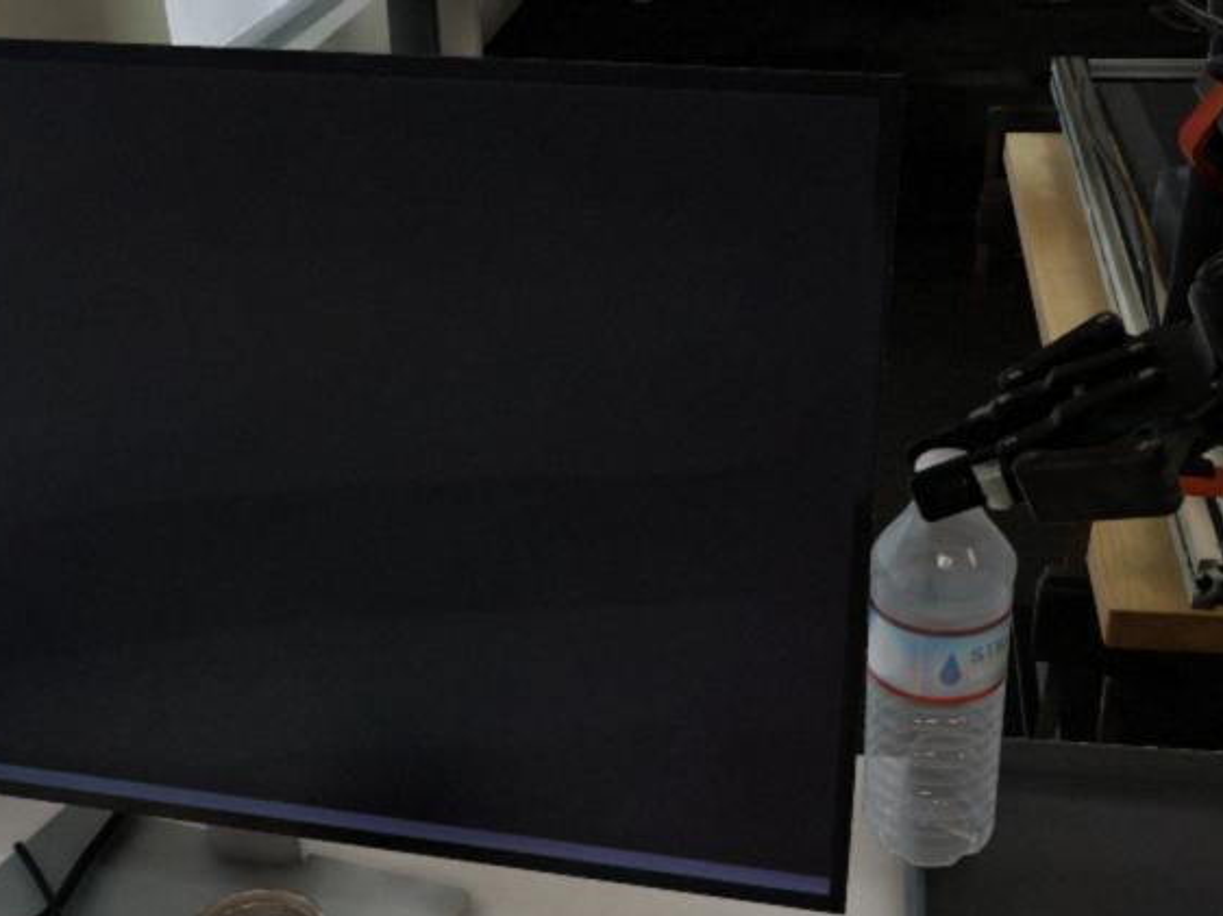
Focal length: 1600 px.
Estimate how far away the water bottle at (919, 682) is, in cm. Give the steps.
Actual size ≈ 6.0 cm
Endpoints: (866, 681), (1005, 686)
Size in pixels = √((1005 - 866)² + (686 - 681)²) = 139 px
Distance = focal length × actual size / size in pixels = 1600 × 6.0 / 139 = 69.1 cm
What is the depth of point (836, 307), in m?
0.510
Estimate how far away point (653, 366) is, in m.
0.534
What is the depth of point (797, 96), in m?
0.482
